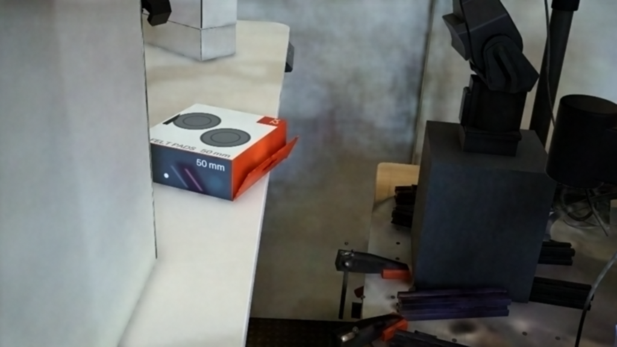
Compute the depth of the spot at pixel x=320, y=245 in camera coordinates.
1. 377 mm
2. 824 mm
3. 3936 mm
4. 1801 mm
4. 1801 mm
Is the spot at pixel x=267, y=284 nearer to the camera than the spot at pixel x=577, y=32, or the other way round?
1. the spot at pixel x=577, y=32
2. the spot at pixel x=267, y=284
1. the spot at pixel x=577, y=32
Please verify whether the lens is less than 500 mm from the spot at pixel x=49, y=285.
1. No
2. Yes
2. Yes
